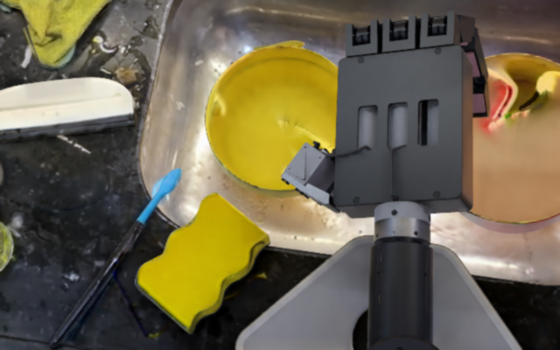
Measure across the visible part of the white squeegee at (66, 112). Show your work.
Actual size ≈ 5.1 cm
Edge pixels: (63, 79), (69, 134)
Size in pixels = √((69 - 63)² + (134 - 79)²) = 55 px
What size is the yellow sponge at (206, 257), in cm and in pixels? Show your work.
Actual size ≈ 10.8 cm
Edge pixels: (161, 309), (244, 215)
Size in pixels = √((244 - 161)² + (309 - 215)²) = 125 px
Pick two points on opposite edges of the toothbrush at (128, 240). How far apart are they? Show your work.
Actual size ≈ 19.2 cm
Edge pixels: (55, 346), (179, 168)
Size in pixels = √((179 - 55)² + (346 - 168)²) = 217 px
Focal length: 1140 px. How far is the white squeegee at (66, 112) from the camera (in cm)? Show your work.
Distance from the camera = focal length × actual size / size in pixels = 1140 × 5.1 / 55 = 105.7 cm
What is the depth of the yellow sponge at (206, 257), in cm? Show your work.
Distance from the camera = focal length × actual size / size in pixels = 1140 × 10.8 / 125 = 98.5 cm
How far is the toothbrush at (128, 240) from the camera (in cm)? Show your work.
Distance from the camera = focal length × actual size / size in pixels = 1140 × 19.2 / 217 = 100.9 cm
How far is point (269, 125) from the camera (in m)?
1.23
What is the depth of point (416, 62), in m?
0.94
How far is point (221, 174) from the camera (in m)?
1.21
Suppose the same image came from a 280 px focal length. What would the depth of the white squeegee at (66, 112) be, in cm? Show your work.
Distance from the camera = focal length × actual size / size in pixels = 280 × 5.1 / 55 = 26.0 cm
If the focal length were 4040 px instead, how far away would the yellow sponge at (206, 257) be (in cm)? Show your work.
Distance from the camera = focal length × actual size / size in pixels = 4040 × 10.8 / 125 = 349.1 cm
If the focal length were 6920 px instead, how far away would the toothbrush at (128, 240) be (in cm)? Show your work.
Distance from the camera = focal length × actual size / size in pixels = 6920 × 19.2 / 217 = 612.3 cm
